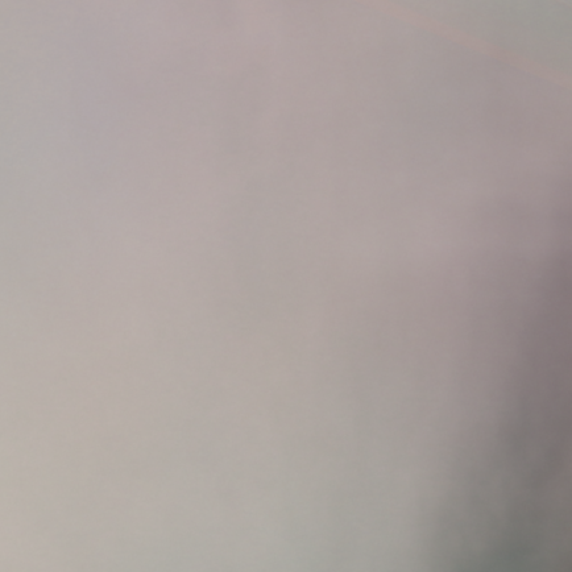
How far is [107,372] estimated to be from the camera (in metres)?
0.20

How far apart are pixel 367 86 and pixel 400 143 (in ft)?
0.05

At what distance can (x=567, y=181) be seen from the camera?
19.0 cm

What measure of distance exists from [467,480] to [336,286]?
1.88 inches

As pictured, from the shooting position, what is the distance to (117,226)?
0.20m

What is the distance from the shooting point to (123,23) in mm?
201

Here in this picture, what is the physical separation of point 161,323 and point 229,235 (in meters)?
0.02

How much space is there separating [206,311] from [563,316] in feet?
0.24

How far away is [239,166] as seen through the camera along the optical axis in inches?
7.74

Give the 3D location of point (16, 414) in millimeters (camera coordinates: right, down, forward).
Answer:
(-56, 27, 197)

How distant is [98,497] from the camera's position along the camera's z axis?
19.4 centimetres

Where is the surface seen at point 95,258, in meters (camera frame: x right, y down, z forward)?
(-0.040, -0.006, 0.198)

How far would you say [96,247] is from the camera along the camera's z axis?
198 mm

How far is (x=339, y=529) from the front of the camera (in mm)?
189

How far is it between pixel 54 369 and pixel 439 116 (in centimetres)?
9.7

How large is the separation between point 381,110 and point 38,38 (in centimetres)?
7.6

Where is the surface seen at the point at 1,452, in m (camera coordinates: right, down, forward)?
(-0.059, 0.034, 0.197)

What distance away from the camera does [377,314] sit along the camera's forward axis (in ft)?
0.63
